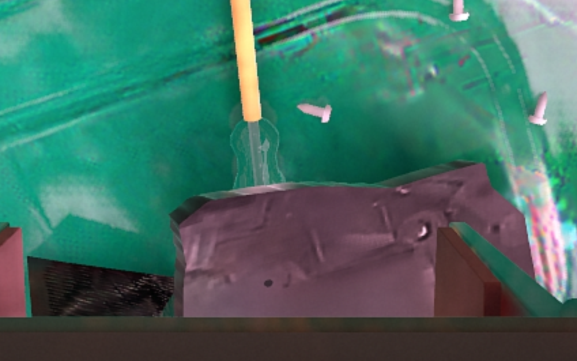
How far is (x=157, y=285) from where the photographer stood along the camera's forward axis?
0.35 m

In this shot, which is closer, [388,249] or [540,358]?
[540,358]

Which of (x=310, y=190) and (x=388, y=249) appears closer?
(x=310, y=190)

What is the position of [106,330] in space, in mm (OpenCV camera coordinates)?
(-22, 18, 104)

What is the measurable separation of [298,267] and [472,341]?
0.22 meters

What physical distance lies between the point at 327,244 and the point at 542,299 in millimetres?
175

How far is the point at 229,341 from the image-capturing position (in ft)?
0.33

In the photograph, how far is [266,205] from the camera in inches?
11.63

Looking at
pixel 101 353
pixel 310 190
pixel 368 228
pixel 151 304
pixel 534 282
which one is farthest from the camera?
pixel 151 304

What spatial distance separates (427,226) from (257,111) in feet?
0.25

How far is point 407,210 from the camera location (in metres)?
0.32

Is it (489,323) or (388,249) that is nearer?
(489,323)

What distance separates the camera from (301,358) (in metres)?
0.10

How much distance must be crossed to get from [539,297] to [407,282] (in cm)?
18.8

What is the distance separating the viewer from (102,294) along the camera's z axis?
1.120 ft

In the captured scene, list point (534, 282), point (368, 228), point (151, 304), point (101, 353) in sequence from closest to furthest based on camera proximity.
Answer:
point (101, 353), point (534, 282), point (368, 228), point (151, 304)

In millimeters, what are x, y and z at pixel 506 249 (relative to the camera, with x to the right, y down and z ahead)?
(82, 26, 332)

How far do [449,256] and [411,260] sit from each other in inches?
5.82

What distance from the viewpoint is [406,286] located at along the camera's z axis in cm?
33.4

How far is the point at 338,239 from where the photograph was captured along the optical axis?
0.32m

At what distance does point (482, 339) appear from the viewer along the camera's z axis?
103 mm

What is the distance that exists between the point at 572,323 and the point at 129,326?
54mm

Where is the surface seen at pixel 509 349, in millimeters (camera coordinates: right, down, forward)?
(25, 19, 100)
